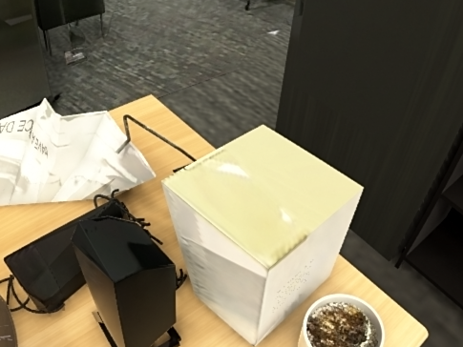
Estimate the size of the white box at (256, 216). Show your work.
Real span ~ 18.1 cm
Opposite edges: (191, 282), (316, 157)
Span in pixels = sqrt((316 - 191)**2 + (282 - 157)**2) = 177 px
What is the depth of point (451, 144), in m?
1.25
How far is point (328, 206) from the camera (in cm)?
34.6
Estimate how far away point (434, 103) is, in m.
1.23
